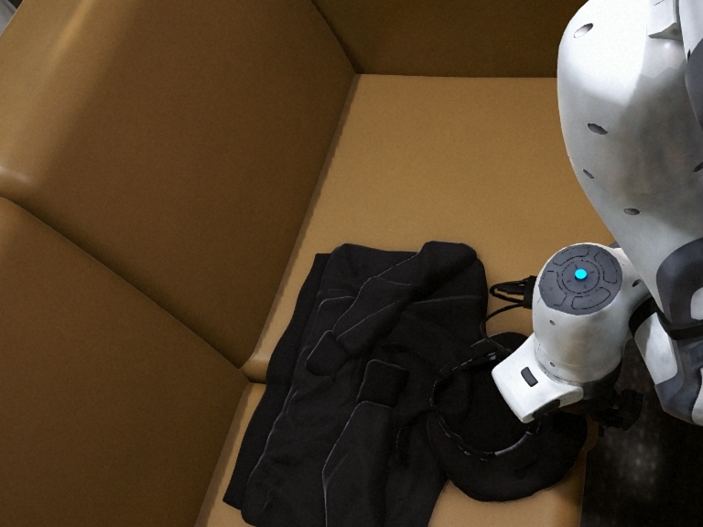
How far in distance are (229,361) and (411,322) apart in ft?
0.893

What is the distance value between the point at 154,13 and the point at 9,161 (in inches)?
11.24

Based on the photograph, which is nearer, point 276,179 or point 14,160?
point 14,160

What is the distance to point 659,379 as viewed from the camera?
72.2 cm

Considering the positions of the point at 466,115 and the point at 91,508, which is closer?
the point at 91,508

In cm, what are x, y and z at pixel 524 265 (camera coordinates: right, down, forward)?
(24.4, 0.3, 117.1)

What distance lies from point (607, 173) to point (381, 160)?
2.689ft

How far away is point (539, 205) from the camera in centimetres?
121.6

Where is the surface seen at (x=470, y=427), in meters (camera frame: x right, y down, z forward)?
(0.152, 0.211, 1.066)

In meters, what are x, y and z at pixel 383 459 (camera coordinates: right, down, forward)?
(0.041, 0.247, 1.047)

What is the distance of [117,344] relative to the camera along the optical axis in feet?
3.289

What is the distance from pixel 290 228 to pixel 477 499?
0.504 metres

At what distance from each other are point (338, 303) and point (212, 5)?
1.477 ft

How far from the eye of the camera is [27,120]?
0.963 metres

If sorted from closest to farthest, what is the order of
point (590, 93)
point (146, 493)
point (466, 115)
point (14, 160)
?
point (590, 93), point (14, 160), point (146, 493), point (466, 115)

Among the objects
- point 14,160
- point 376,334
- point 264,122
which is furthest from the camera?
point 264,122

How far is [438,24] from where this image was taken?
133.1cm

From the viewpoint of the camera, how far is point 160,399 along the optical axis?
3.453 feet

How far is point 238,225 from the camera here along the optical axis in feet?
3.868

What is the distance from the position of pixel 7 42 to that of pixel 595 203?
30.90 inches

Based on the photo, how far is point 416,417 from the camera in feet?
3.534

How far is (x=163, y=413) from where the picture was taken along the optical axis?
3.462 feet

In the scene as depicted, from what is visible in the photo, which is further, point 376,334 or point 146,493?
point 376,334
